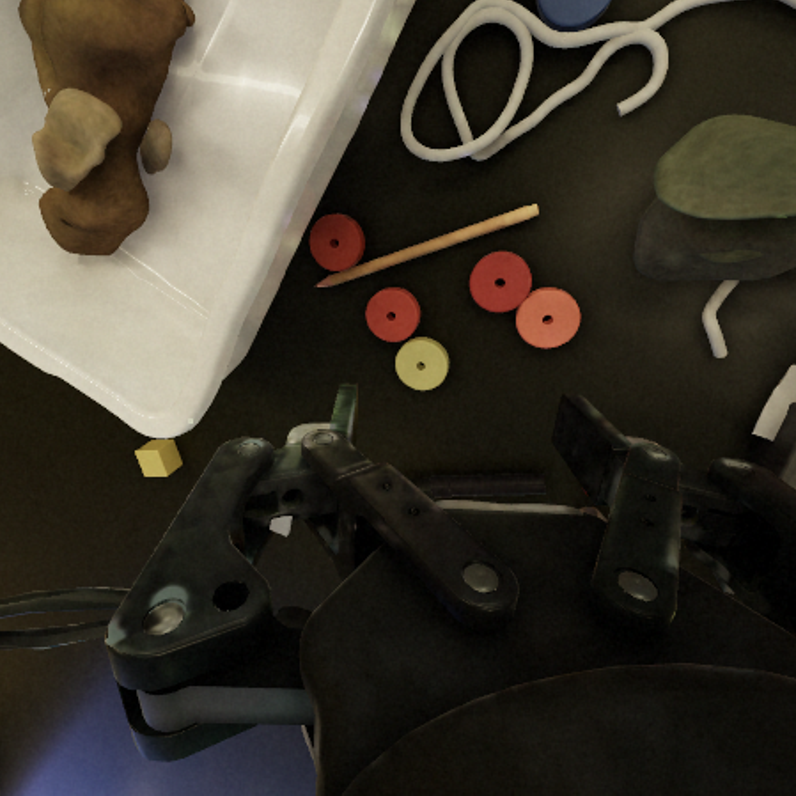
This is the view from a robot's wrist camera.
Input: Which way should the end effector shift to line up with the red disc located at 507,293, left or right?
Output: right
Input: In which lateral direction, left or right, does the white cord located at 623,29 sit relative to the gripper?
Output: right
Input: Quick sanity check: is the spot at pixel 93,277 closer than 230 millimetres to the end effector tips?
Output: nope
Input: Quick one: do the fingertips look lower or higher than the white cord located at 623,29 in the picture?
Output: lower
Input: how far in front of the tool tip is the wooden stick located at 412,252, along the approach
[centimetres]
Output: 13.2 centimetres
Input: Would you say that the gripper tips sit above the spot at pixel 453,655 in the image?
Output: yep
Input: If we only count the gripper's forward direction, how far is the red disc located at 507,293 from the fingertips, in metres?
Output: 0.111 metres
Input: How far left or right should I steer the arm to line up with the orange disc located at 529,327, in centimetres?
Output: right: 6.4 centimetres
